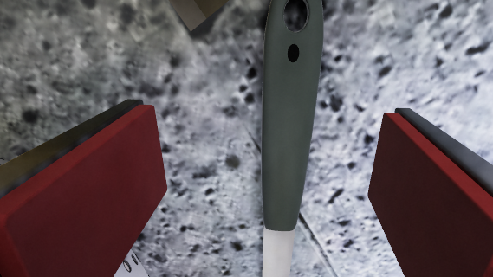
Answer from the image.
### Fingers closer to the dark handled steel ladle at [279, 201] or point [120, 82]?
the dark handled steel ladle at [279, 201]

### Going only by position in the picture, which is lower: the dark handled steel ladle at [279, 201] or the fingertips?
the dark handled steel ladle at [279, 201]

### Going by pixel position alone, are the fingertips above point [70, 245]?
yes

